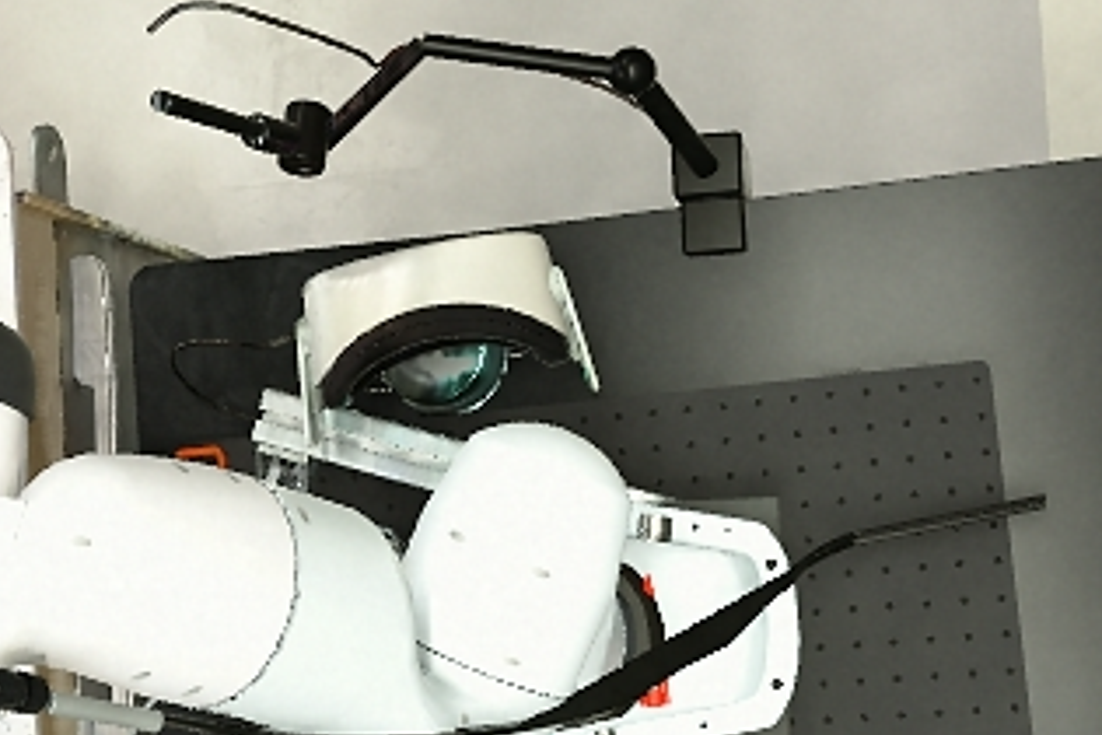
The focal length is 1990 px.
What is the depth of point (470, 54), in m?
1.345
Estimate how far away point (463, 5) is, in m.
2.245
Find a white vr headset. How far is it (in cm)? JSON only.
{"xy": [369, 306], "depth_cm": 134.4}
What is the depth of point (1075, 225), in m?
1.389
